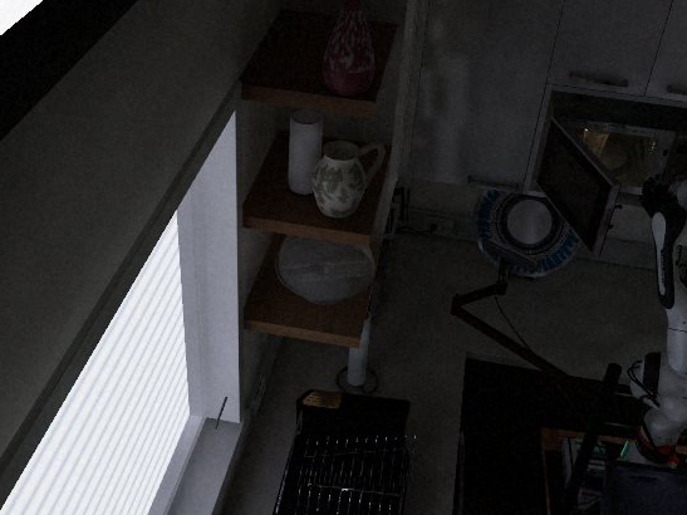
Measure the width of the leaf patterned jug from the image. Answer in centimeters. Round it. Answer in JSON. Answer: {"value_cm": 13}
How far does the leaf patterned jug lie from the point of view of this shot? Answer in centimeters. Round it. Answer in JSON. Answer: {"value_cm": 209}
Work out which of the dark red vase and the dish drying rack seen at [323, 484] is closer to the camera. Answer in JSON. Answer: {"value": "dark red vase"}
